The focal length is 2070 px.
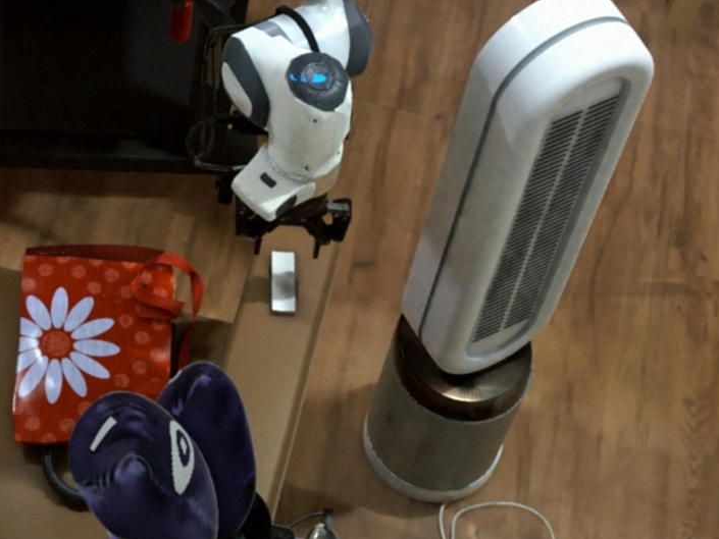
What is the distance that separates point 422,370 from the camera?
302.5 cm

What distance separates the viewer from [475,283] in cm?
275.7

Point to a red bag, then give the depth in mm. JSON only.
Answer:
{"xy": [123, 326], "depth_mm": 2746}

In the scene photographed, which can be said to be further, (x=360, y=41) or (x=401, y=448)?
(x=401, y=448)

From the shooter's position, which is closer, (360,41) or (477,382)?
(360,41)

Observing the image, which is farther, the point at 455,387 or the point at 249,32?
the point at 455,387

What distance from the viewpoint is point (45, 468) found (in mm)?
2657

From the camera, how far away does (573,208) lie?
2755 mm

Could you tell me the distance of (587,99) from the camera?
8.251 ft

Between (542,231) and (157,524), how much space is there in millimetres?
932

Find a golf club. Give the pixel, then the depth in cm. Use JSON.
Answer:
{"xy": [158, 473], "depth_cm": 199.7}

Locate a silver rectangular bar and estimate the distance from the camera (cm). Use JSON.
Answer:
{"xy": [286, 262], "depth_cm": 261.8}

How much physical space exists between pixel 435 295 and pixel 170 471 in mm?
904

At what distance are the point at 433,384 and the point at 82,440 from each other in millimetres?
1070

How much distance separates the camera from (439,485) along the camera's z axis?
3216 millimetres

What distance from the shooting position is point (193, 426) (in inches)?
81.84

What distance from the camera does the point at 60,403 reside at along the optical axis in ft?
8.773

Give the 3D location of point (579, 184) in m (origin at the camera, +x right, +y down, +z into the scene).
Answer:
(0.287, -0.110, 2.700)

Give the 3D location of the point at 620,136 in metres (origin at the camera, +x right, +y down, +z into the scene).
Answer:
(0.330, -0.169, 2.615)

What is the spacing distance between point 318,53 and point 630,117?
0.487 meters
